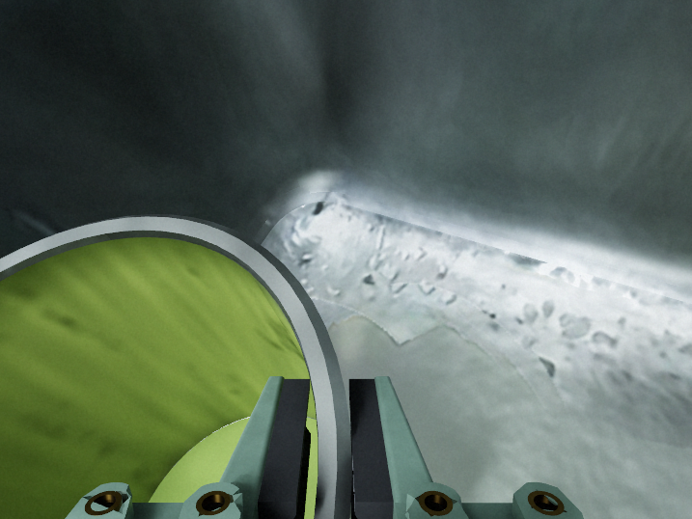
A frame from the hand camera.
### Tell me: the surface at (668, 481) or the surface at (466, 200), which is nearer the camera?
surface at (668, 481)

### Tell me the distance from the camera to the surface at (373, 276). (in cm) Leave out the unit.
40.6

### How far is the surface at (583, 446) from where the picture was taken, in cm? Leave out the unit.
30.6

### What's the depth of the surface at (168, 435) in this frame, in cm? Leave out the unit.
29.0

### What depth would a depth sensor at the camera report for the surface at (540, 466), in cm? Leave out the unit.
30.6

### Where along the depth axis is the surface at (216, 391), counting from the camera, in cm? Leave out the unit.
28.3

